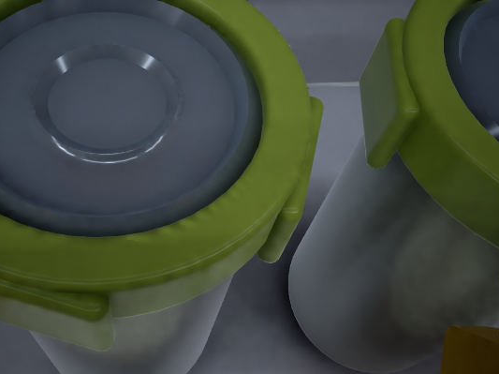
Gripper-to-point at 219,100 alignment offset, please.
4 millimeters to the right; 41 millimeters up

in my own camera frame should I move up or down so I'm pointing straight at the point at 444,235
up

Does the point at 444,235 lie left or right of the jaws?
right

How far does the hand need to go straight ahead to be even with the point at 219,100?
14 millimeters

